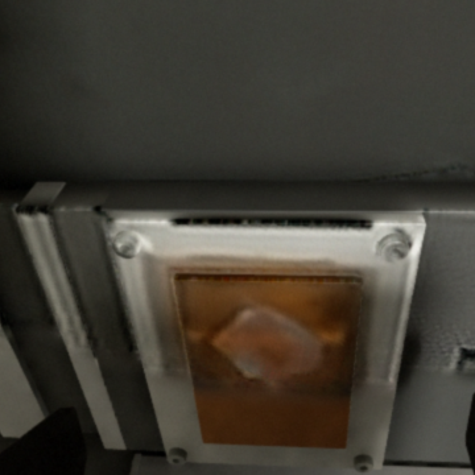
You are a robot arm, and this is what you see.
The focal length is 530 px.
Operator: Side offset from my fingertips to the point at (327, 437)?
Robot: Right 15 mm.
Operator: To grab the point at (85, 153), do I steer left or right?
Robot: Left.
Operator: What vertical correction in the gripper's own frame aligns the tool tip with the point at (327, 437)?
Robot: Down 29 mm.
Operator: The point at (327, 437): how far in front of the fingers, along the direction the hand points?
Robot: Roughly 23 mm.
